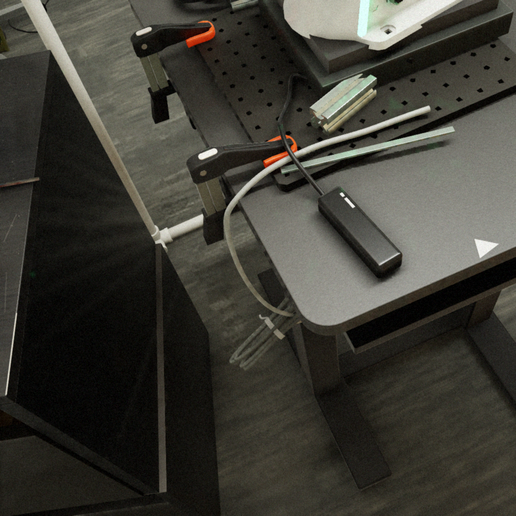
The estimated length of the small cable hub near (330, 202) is 0.102 m.
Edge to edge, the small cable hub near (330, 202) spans 0.032 m.
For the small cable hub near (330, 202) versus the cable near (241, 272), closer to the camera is the small cable hub.
